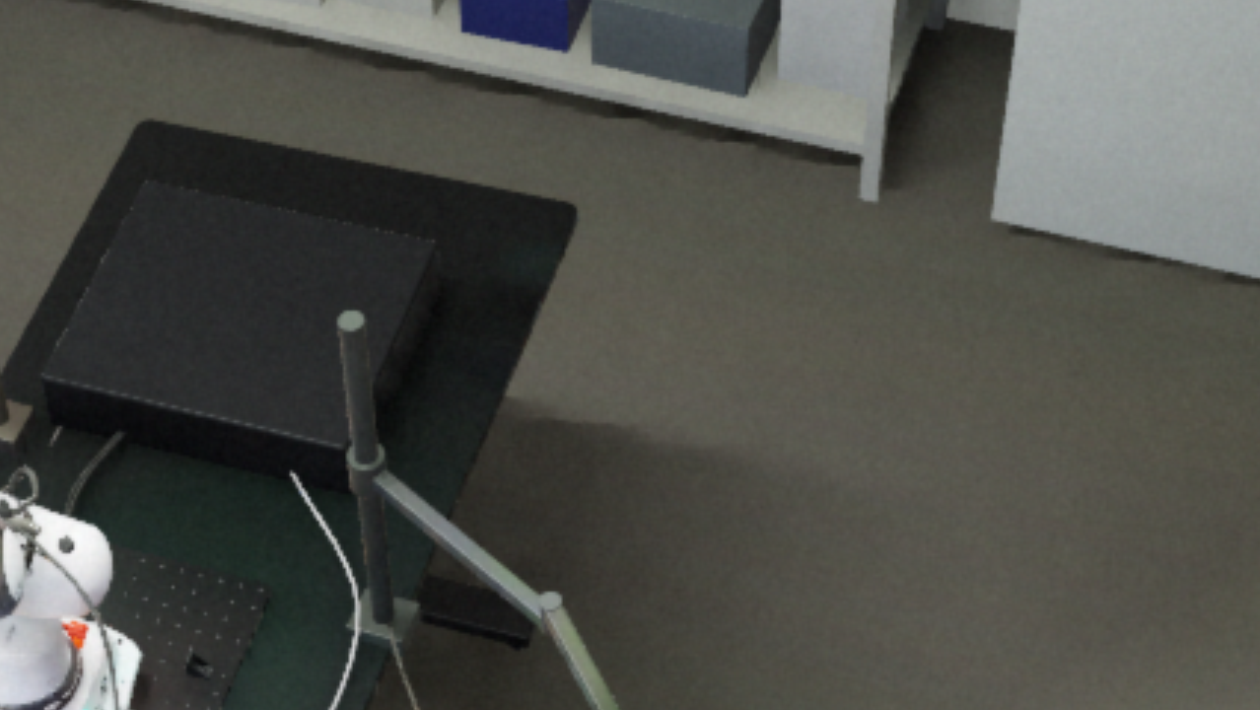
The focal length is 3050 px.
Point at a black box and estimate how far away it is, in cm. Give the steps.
Location: (187, 270)
Opposite edges: (83, 294), (404, 371)
Apparent size = sqrt((404 - 83)**2 + (371 - 294)**2) = 330 px
Physical size ~ 41.4 cm
Depth = focal length * physical size / apparent size = 3050 * 41.4 / 330 = 382.6 cm
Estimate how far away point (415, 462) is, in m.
3.710
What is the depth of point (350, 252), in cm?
381.3
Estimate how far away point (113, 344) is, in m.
3.754
